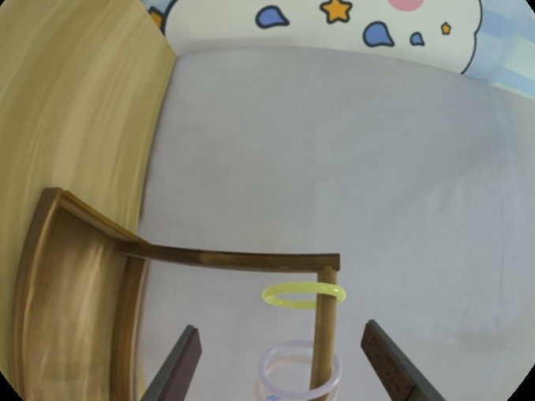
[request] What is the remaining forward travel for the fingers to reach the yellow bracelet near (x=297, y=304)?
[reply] 9.3 centimeters
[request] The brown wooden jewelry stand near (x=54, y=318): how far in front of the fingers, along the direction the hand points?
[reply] 0.6 centimeters
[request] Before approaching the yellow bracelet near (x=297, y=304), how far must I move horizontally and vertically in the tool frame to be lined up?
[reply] right by 2.2 centimeters, then down by 2.9 centimeters
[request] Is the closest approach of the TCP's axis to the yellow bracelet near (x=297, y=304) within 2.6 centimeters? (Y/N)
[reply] N
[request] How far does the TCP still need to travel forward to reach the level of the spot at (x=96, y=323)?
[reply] 5.4 centimeters
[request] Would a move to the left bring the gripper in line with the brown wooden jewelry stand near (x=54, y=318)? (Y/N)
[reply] Y
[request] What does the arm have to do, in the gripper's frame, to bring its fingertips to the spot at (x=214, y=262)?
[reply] left by 5.7 centimeters, then up by 1.6 centimeters, then forward by 9.1 centimeters
